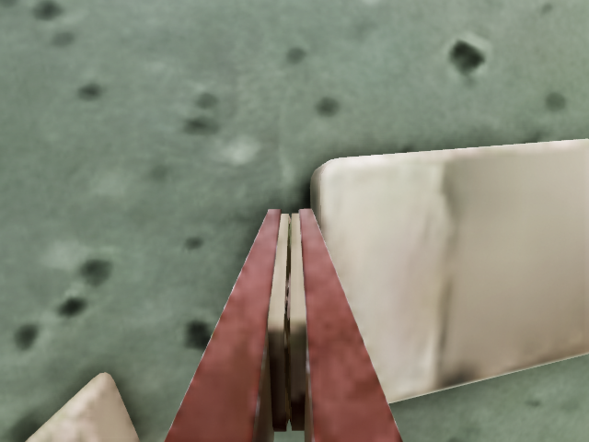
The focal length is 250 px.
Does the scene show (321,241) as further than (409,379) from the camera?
No

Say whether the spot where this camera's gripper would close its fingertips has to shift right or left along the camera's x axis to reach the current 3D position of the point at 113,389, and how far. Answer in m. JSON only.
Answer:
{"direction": "left", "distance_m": 0.049}

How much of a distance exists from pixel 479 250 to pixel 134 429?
11.5 cm

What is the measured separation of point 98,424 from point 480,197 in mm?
120

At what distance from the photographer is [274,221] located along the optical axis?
0.058 m

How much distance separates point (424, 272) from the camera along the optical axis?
7.3 centimetres

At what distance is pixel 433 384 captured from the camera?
2.97 inches

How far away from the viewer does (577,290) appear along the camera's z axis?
0.084 meters

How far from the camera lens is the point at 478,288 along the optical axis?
0.253ft

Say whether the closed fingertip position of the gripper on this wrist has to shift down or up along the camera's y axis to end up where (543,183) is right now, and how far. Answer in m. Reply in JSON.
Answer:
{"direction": "up", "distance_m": 0.020}

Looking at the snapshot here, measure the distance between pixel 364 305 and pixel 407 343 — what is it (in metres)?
0.018

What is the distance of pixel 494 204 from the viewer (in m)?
0.077

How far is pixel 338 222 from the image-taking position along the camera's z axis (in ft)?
0.224

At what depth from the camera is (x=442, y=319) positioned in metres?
0.075

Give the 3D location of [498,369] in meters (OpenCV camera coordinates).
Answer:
(0.066, 0.048, 0.080)

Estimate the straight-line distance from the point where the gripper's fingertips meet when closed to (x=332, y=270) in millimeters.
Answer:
32

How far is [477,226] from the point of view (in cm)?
7.6

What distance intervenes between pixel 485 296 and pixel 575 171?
2.06 inches

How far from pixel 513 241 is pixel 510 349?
0.035 meters

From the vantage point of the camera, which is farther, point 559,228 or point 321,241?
point 559,228

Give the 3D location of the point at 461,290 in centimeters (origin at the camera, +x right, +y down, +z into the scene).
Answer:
(5.1, 2.1, 7.6)

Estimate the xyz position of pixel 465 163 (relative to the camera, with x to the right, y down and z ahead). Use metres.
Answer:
(0.051, -0.017, 0.075)

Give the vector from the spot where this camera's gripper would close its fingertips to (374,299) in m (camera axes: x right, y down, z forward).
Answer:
(0.024, 0.015, 0.001)
